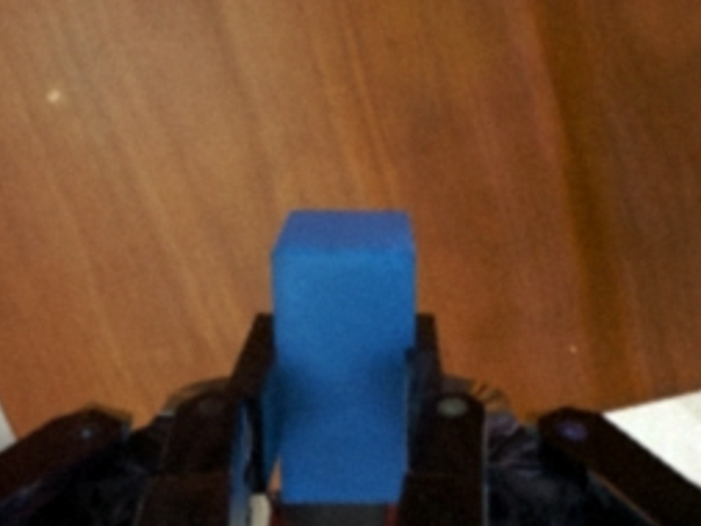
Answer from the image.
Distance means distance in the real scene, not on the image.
how far apart the point at (123, 101) and the point at (500, 76)
14.2 centimeters.
The point at (361, 125) vs the point at (433, 339): is the first one farther from the camera? Answer yes or no.
Yes.
Is the point at (500, 76) more distant from the camera than 20 centimeters? Answer yes or no.
Yes.
Say the depth of the point at (192, 87).
24.8 centimeters.
I'm checking: the point at (117, 289) further than 60 centimeters from the camera? Answer yes or no.
No.
Guess how far the point at (322, 6) is from the lens.
23.5 centimeters.
how far between the point at (433, 339) and the point at (322, 6)
14.5 centimeters.
How far does the camera sit from the point at (123, 101)?
25.1 centimeters.
